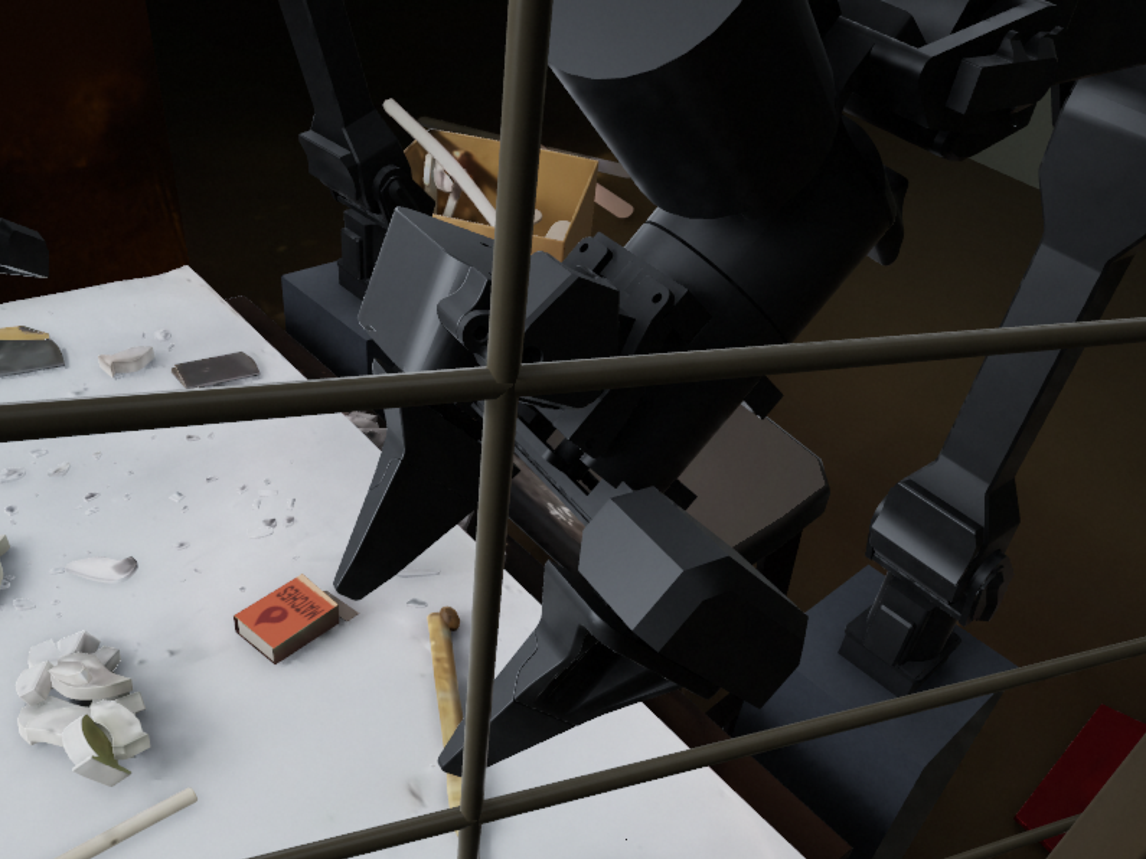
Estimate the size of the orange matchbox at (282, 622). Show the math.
Actual size ~ 5.8 cm
Edge pixels: (249, 643), (330, 593)
Size in the image = sqrt((330 - 249)**2 + (643 - 593)**2) = 95 px
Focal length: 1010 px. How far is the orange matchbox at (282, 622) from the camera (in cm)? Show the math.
Depth = focal length * actual size / size in the image = 1010 * 5.8 / 95 = 61.7 cm
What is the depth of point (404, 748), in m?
0.61
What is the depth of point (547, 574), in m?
0.26
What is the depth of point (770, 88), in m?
0.22
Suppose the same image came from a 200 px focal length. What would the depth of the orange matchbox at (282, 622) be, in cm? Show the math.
Depth = focal length * actual size / size in the image = 200 * 5.8 / 95 = 12.2 cm
